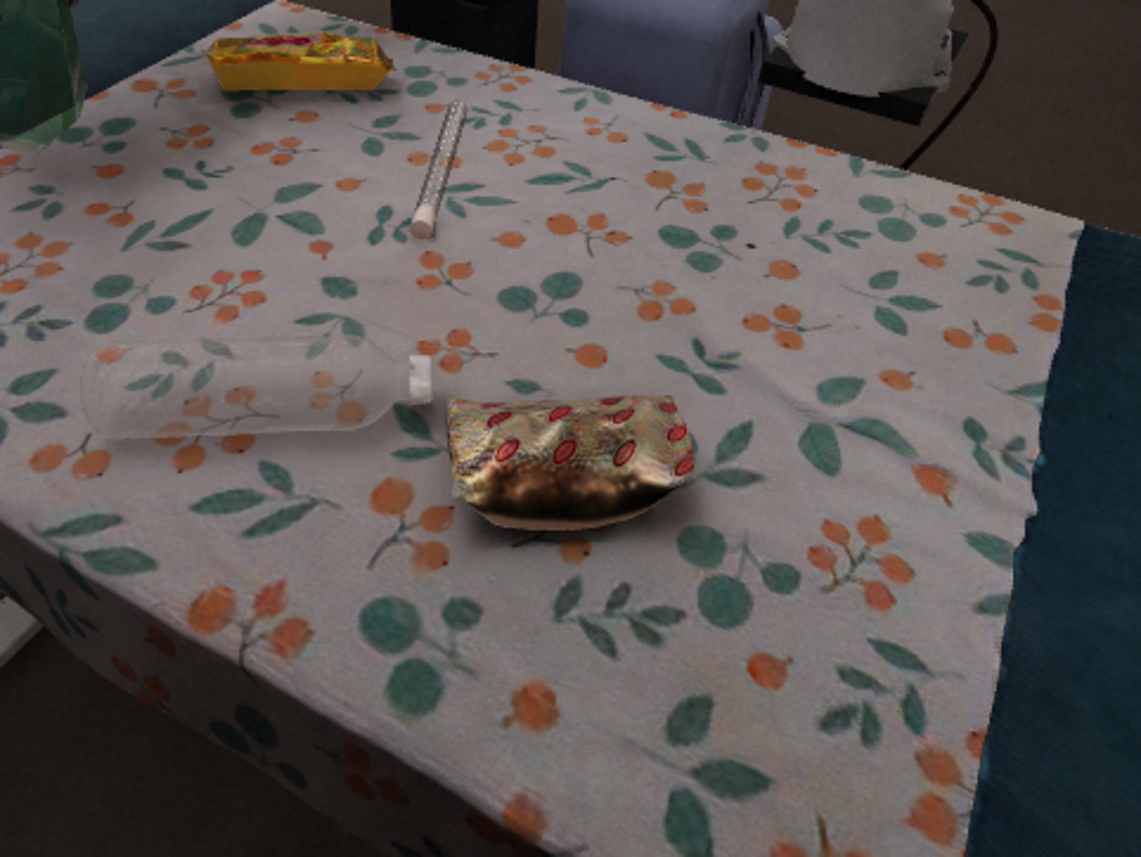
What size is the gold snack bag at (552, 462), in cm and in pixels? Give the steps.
Physical size ≈ 14.3 cm
Opposite edges: (452, 462), (693, 462)
Size in the image = 693 - 452 = 241 px
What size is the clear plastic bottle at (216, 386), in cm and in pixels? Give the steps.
Physical size ≈ 20.0 cm
Opposite edges: (80, 391), (409, 380)
Size in the image = sqrt((409 - 80)^2 + (391 - 380)^2) = 329 px
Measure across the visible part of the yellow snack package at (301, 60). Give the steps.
Physical size ≈ 18.2 cm
Opposite edges: (208, 60), (392, 60)
Size in the image = 392 - 208 = 184 px
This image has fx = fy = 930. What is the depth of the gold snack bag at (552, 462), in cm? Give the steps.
Distance from the camera = focal length * physical size / size in the image = 930 * 14.3 / 241 = 55.2 cm
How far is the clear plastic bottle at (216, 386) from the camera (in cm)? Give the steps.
Distance from the camera = focal length * physical size / size in the image = 930 * 20.0 / 329 = 56.5 cm
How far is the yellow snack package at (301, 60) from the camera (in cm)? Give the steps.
Distance from the camera = focal length * physical size / size in the image = 930 * 18.2 / 184 = 92.0 cm
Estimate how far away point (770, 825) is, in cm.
44.1
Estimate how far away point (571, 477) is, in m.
0.55
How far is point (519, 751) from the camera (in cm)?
46.4
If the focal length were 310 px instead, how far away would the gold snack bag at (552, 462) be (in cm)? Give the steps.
Distance from the camera = focal length * physical size / size in the image = 310 * 14.3 / 241 = 18.4 cm
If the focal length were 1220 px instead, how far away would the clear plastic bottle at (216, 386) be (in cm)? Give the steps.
Distance from the camera = focal length * physical size / size in the image = 1220 * 20.0 / 329 = 74.2 cm
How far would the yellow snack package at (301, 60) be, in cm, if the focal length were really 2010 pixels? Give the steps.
Distance from the camera = focal length * physical size / size in the image = 2010 * 18.2 / 184 = 198.8 cm
